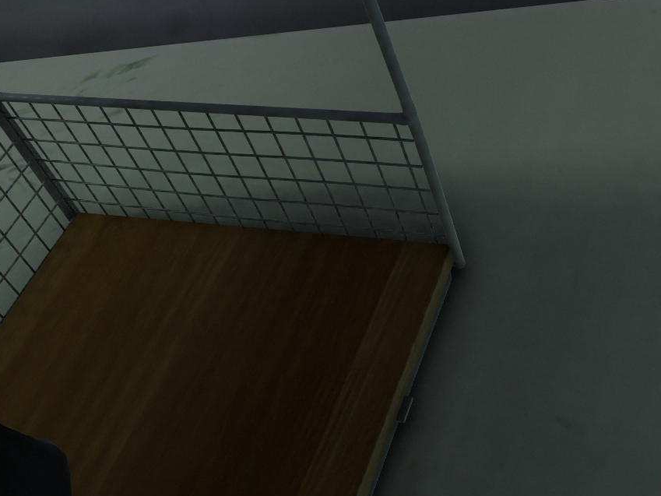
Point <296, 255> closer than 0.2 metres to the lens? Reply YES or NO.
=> NO
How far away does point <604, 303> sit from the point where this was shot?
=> Depth: 0.344 metres.
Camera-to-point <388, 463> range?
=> Roughly 0.327 metres.
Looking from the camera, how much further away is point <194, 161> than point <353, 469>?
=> 0.160 metres.
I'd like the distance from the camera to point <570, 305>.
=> Approximately 0.348 metres.
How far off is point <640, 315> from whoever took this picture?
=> It's about 0.335 metres away.
